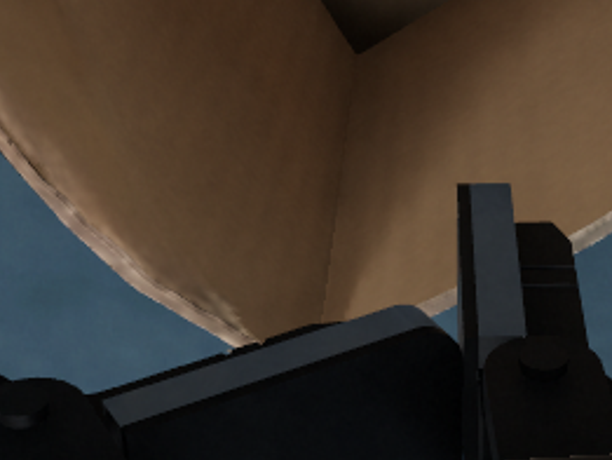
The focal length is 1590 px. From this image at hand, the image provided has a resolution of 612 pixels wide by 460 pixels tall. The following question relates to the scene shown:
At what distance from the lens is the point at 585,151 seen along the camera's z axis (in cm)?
29.3

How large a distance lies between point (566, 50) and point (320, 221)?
6.4 cm

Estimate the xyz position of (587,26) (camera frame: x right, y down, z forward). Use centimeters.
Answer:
(6.0, -4.4, 33.8)

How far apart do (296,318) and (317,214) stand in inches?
1.56

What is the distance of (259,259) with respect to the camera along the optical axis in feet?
1.01

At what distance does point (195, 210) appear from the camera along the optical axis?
0.997 ft

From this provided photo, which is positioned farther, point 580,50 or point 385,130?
point 385,130

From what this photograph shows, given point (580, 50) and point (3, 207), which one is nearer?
point (580, 50)

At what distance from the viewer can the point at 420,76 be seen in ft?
1.24

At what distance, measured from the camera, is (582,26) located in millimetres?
339

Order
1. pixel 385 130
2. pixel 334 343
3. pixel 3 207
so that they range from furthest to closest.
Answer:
1. pixel 3 207
2. pixel 385 130
3. pixel 334 343

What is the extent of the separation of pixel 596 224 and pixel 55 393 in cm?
13.4

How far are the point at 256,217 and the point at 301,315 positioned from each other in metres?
0.03

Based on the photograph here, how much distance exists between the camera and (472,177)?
314mm

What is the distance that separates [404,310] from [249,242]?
14.0 cm

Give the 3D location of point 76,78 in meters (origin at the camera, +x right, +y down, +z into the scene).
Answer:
(-0.041, -0.027, 0.295)

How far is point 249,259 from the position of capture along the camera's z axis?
1.000ft

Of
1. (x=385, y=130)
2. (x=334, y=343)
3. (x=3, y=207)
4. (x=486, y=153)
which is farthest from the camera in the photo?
(x=3, y=207)

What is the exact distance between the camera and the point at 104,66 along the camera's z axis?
303 mm

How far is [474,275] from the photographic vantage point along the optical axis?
6.93 inches

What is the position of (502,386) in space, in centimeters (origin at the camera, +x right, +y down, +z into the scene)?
(1.9, 1.5, 15.6)

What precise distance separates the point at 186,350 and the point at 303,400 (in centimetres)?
31.5
